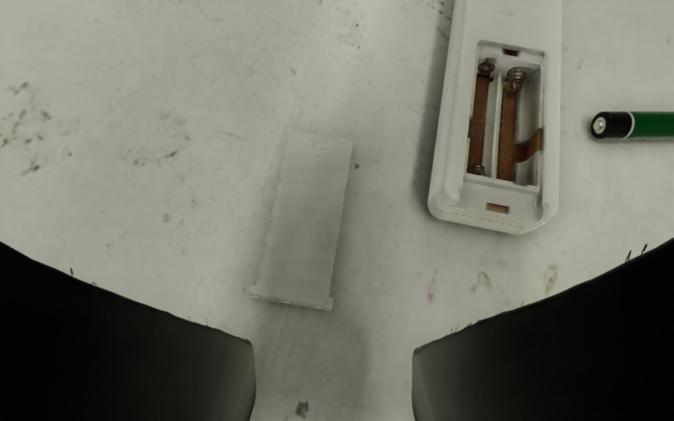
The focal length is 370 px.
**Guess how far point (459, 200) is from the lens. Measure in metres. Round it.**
About 0.11 metres

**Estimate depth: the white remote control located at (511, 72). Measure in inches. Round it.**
About 5 inches

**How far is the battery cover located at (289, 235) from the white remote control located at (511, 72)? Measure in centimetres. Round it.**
About 10 centimetres

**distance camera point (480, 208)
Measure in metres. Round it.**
About 0.11 metres

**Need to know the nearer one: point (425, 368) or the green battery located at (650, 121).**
Point (425, 368)

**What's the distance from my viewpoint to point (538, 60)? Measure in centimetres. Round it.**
About 13 centimetres

